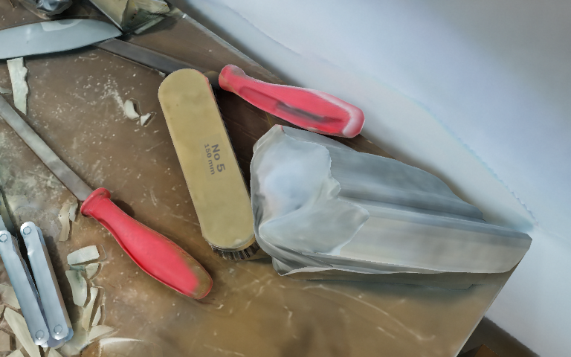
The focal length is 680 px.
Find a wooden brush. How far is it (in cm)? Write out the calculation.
Pixel: (223, 226)
Opposite edges: (180, 69), (241, 259)
Apparent span = sqrt((241 - 180)**2 + (259 - 69)**2) = 200 px
True span ~ 15.2 cm
Depth = focal length * true span / apparent span = 680 * 15.2 / 200 = 51.7 cm
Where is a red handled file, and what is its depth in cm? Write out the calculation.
Pixel: (189, 274)
Opposite edges: (85, 217), (107, 190)
Apparent span = sqrt((107 - 85)**2 + (217 - 190)**2) = 35 px
True span ~ 2.6 cm
Depth = focal length * true span / apparent span = 680 * 2.6 / 35 = 50.5 cm
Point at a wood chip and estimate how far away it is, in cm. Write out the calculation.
Pixel: (81, 288)
Opposite edges: (73, 270), (84, 305)
Apparent span = sqrt((84 - 73)**2 + (305 - 270)**2) = 37 px
True span ~ 2.9 cm
Depth = focal length * true span / apparent span = 680 * 2.9 / 37 = 53.3 cm
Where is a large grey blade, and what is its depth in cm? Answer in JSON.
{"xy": [53, 41], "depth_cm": 57.0}
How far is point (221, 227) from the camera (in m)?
0.475
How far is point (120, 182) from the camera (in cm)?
52.9
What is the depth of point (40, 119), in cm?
55.3
